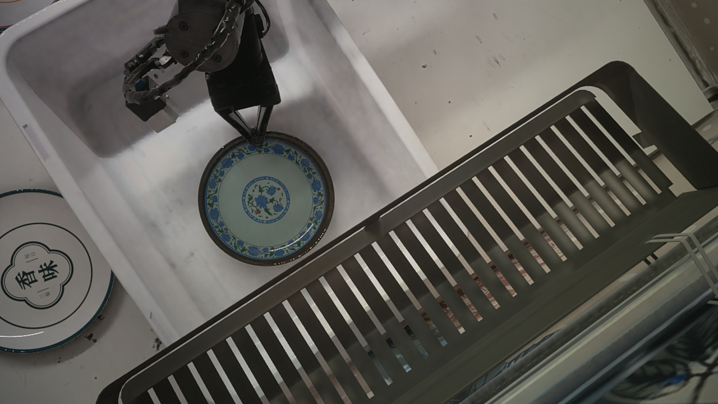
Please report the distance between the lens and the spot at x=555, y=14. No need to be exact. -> around 33 in
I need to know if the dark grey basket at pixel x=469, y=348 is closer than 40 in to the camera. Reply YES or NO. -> YES
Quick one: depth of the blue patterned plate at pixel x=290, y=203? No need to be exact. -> around 28 in
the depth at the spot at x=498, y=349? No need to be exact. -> around 14 in
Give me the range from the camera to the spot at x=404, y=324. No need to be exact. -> around 30 in
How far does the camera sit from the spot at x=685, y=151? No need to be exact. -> around 16 in
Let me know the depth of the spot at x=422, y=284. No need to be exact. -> around 16 in
